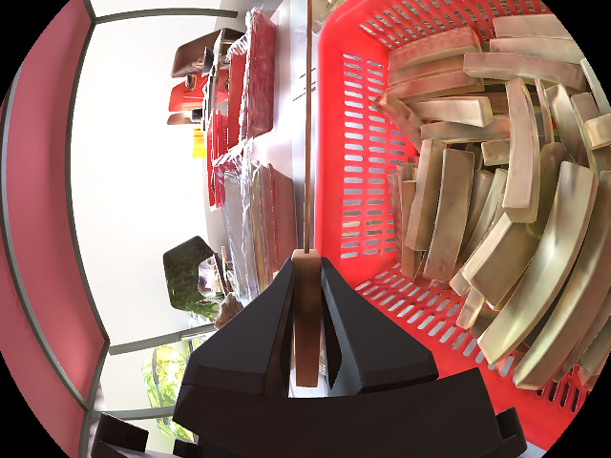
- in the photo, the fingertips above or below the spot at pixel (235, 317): Above
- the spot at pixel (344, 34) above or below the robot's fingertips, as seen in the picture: Above
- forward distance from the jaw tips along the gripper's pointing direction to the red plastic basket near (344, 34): 5.4 inches
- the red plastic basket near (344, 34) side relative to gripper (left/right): Right
